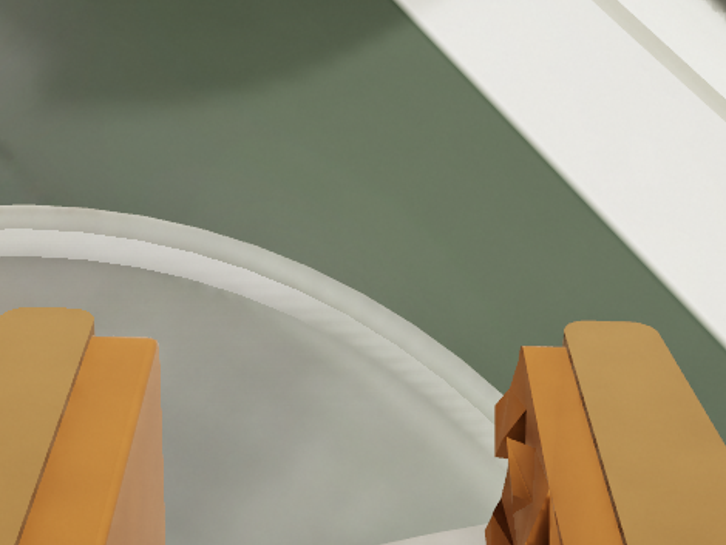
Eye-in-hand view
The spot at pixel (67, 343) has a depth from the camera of 62 millimetres.
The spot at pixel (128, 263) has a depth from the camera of 167 millimetres.
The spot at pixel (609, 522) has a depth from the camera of 52 millimetres.
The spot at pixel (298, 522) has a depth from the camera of 158 millimetres.
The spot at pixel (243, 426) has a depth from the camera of 161 millimetres.
